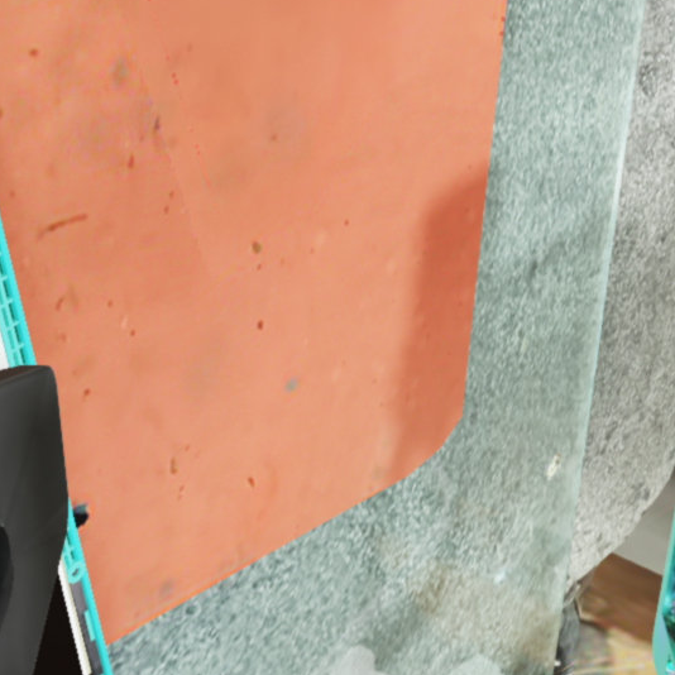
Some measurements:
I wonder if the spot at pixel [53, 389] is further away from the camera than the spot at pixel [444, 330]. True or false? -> false
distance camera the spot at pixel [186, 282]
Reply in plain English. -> 325 millimeters from the camera.
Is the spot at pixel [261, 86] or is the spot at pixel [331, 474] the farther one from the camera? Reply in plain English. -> The more distant is the spot at pixel [331, 474].
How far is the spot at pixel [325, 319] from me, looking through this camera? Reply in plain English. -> Roughly 366 millimeters.
